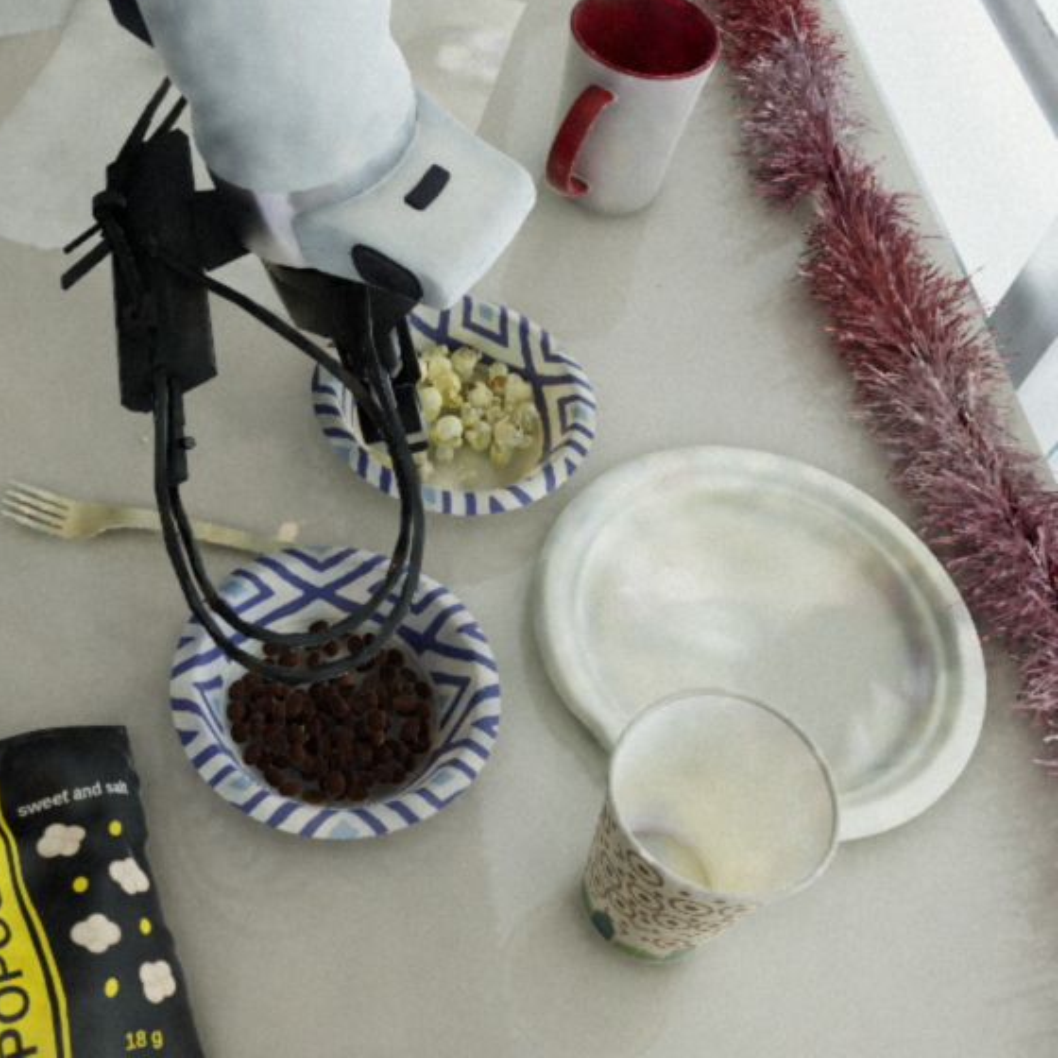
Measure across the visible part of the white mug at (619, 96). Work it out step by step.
Real span: about 8.0 cm
Edges: (561, 70), (683, 126)
Span in pixels = sqrt((683 - 561)^2 + (126 - 70)^2) = 134 px
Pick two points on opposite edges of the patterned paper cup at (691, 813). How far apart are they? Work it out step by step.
Real span: about 8.3 cm
Edges: (636, 716), (749, 914)
Span in pixels = sqrt((749 - 636)^2 + (914 - 716)^2) = 228 px
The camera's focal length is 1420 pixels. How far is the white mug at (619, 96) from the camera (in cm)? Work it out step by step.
Depth = focal length * real span / span in pixels = 1420 * 8.0 / 134 = 84.8 cm
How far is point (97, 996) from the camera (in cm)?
53.8
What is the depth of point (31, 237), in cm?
83.6
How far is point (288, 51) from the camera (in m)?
0.479
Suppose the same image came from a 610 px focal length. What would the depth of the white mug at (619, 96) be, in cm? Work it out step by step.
Depth = focal length * real span / span in pixels = 610 * 8.0 / 134 = 36.4 cm
